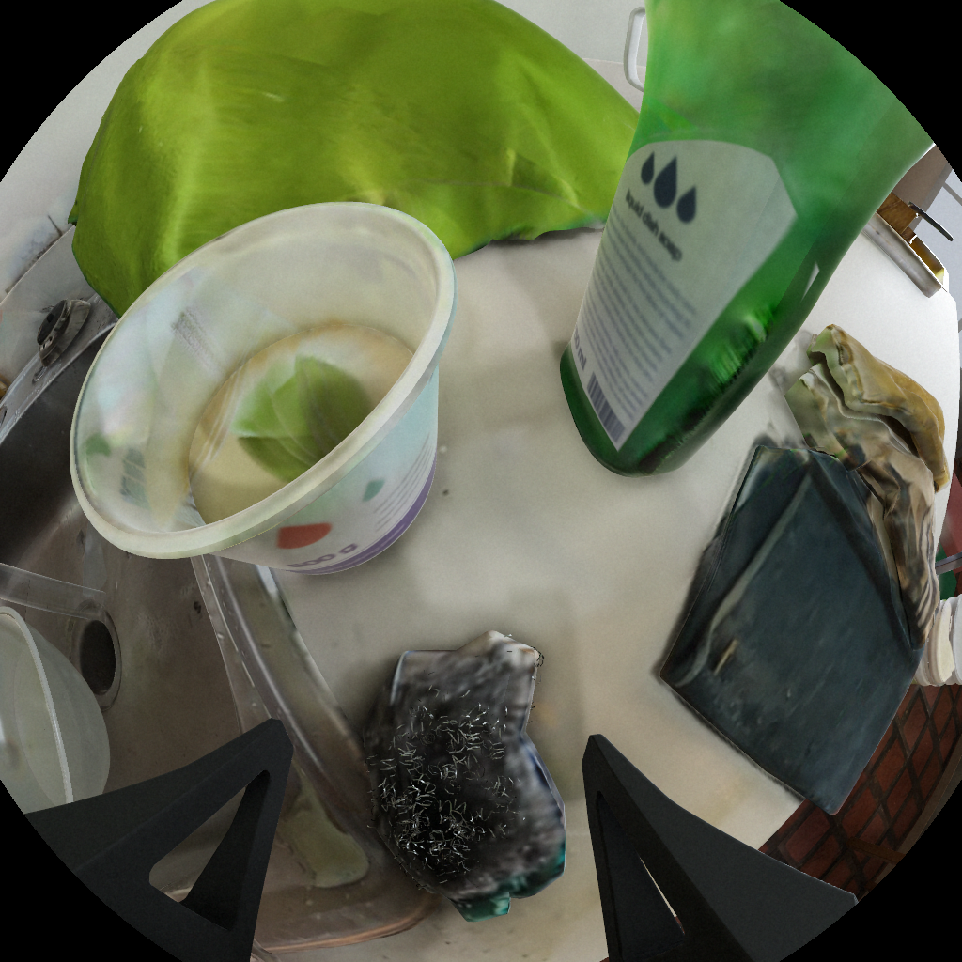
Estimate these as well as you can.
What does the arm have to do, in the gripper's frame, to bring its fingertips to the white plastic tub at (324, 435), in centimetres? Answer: 4.1 cm left, 7.2 cm up and 6.3 cm forward to get there.
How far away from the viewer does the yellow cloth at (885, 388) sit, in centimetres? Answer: The depth is 12.3 cm.
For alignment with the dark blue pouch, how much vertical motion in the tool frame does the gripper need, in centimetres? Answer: Should be 0.9 cm up.
